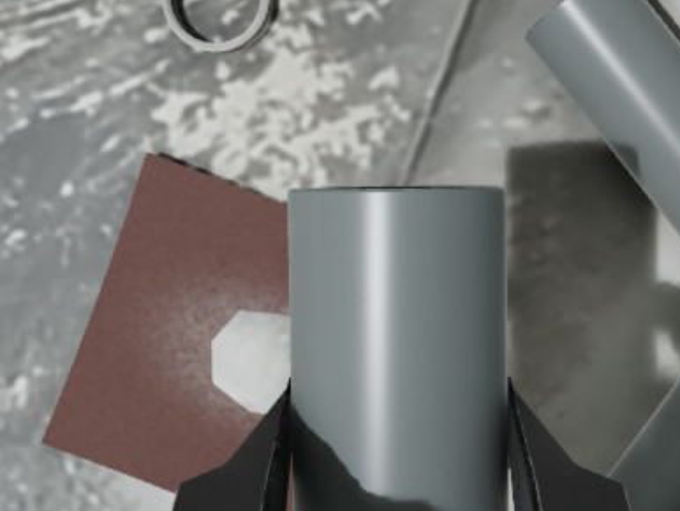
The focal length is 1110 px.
- Looking at this photo, what's the depth of the long grey pipe near [673, 455]? Round it. Use a full sentence.
- The long grey pipe near [673, 455] has a depth from the camera of 8 in.
- Estimate the camera's range to the spot at [397, 249]. Round it. Tell me briefly.
- The spot at [397, 249] is at a depth of 6 in.
- how far between the brown sandpaper near [171, 432] and the spot at [120, 254]
Round it. Use a full sentence.
- The direct distance between the brown sandpaper near [171, 432] and the spot at [120, 254] works out to 2 in.
- closest to cam between the short grey pipe near [430, 455] and the brown sandpaper near [171, 432]? Use a full sentence.
- In the depth comparison of the short grey pipe near [430, 455] and the brown sandpaper near [171, 432], the closer one is the short grey pipe.
- Please estimate how far the spot at [171, 406] lies from the long grey pipe near [673, 455]. Round it. Use a full sentence.
- From the spot at [171, 406] to the long grey pipe near [673, 455] it is 5 in.
- Estimate the distance from the camera to the spot at [206, 275]. Round it. Use a full sentence.
- The spot at [206, 275] lies at roughly 11 in from the camera.
- the spot at [582, 488] vs the spot at [171, 406], which is further away
Use a full sentence.
- In this photo, of the spot at [582, 488] and the spot at [171, 406], the more distant one is the spot at [171, 406].
